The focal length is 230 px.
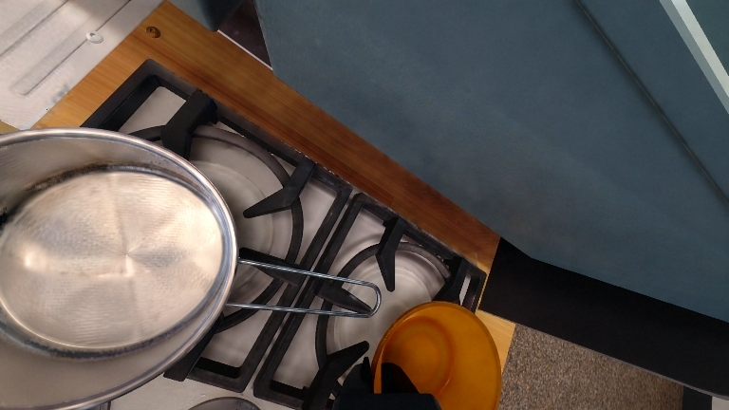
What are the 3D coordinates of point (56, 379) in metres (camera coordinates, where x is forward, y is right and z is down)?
(0.085, -0.112, 0.064)

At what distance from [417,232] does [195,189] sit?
14.3 centimetres

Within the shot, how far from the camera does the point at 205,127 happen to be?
13.0cm

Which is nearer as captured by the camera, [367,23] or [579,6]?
[579,6]

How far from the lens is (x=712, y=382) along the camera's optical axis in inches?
4.22

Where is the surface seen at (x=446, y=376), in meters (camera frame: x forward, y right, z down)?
(0.150, 0.053, 0.110)

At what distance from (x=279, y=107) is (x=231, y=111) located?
0.130 feet

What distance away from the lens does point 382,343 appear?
11.8 cm

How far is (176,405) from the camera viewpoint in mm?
125

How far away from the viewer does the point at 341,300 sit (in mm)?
144

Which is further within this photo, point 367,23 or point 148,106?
point 148,106

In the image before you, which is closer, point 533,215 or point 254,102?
point 533,215

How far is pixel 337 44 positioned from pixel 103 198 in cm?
12.4

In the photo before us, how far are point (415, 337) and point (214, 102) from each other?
184 mm

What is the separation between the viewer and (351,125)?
132 mm

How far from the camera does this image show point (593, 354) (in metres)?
1.149

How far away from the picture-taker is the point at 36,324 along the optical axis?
9.4 cm
